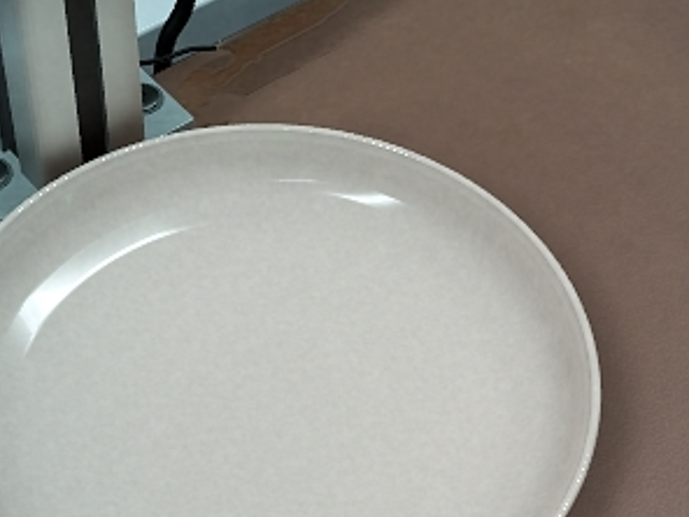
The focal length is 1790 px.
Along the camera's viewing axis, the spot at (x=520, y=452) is 53.5 centimetres out.
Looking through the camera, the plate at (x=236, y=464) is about 53.8 centimetres away.
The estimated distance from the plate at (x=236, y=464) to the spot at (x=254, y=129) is 11.7 centimetres.
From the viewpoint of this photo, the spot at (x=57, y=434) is 53.9 centimetres away.
